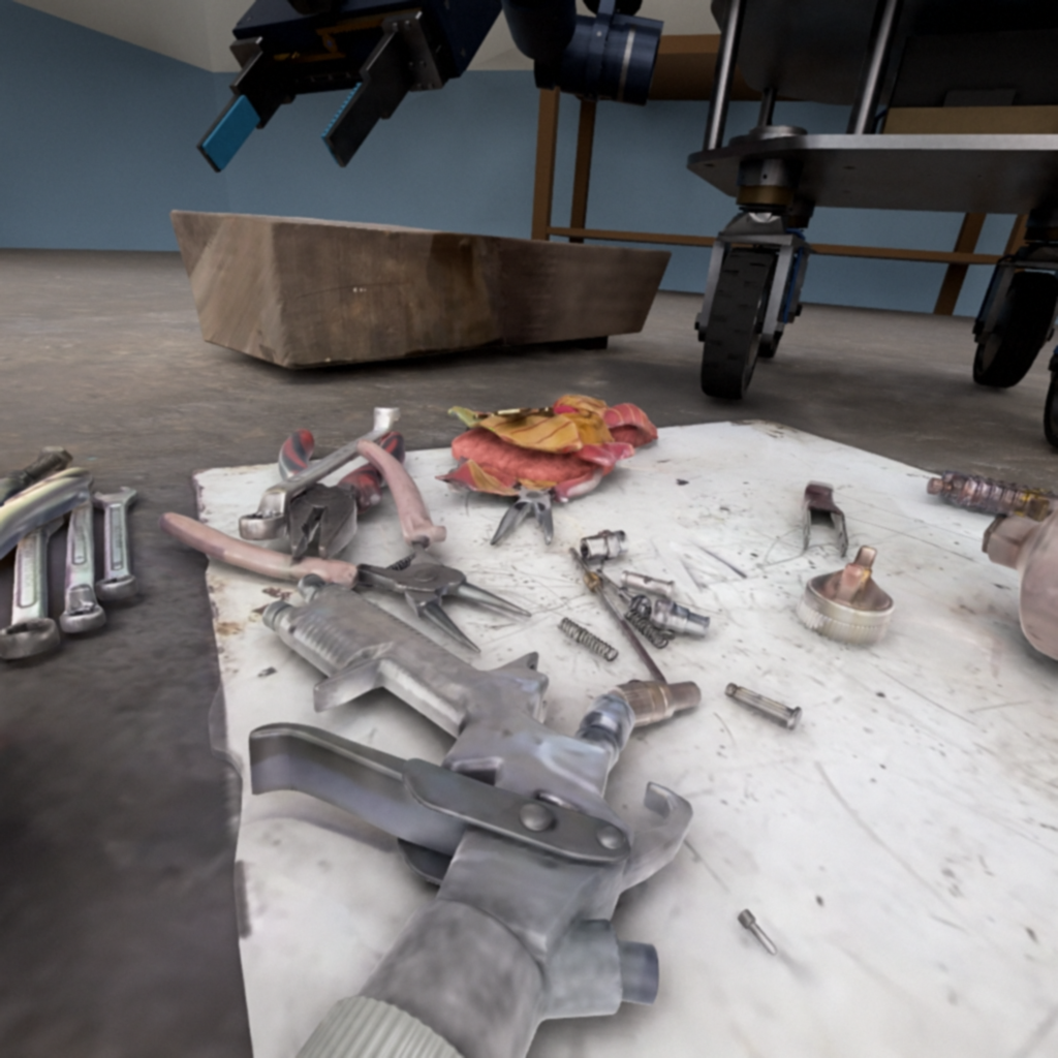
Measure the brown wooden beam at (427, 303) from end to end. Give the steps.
Real size ≈ 66.3 cm
Edges: (190, 285), (645, 320)
Size in the image = √((645 - 190)² + (320 - 285)²) = 456 px
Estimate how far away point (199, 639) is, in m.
0.242
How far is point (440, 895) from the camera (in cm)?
12.2
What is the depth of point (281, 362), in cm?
63.2
